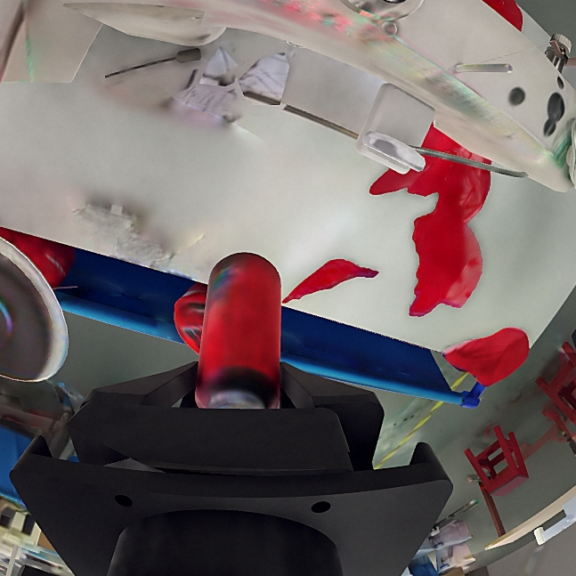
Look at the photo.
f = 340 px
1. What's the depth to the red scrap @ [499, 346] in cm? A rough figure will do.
around 57 centimeters
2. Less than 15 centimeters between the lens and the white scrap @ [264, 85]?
no
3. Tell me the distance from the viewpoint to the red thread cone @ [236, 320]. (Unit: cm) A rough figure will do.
around 16 centimeters
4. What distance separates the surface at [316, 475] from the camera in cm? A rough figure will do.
around 6 centimeters
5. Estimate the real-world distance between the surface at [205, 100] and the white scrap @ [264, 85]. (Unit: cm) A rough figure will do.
around 7 centimeters
